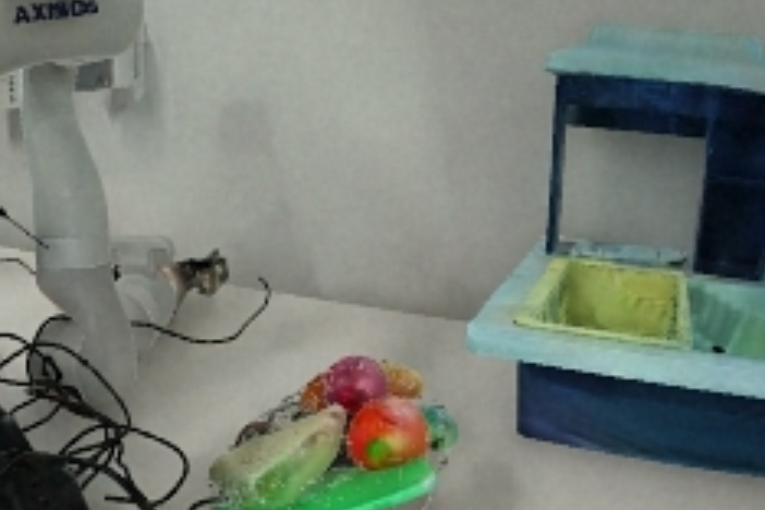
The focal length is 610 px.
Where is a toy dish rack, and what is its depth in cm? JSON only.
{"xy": [590, 299], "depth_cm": 58.3}
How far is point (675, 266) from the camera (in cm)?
56.3
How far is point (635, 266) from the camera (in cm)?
57.0
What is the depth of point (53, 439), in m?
0.45
